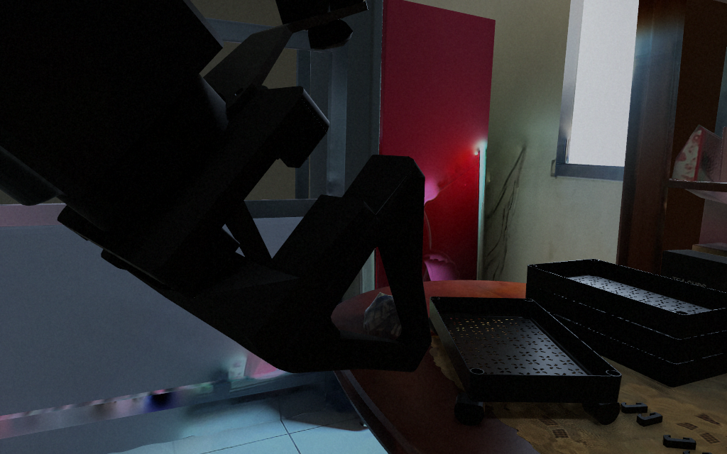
Of the two, the black hooked clip near (692, 443) and pixel (308, 277), the farther is the black hooked clip near (692, 443).
The camera's distance to pixel (605, 341) is greater than its distance to pixel (211, 150) by 688 mm.
Depth comparison of the black tray near (673, 289) and pixel (129, 15): the farther is the black tray near (673, 289).
Pixel (18, 196) lies at roughly 136 mm from the camera.
Comparing pixel (60, 78) and pixel (701, 337), the more distant object is pixel (701, 337).
The black tray near (673, 289) and pixel (605, 341) are 200 mm apart.
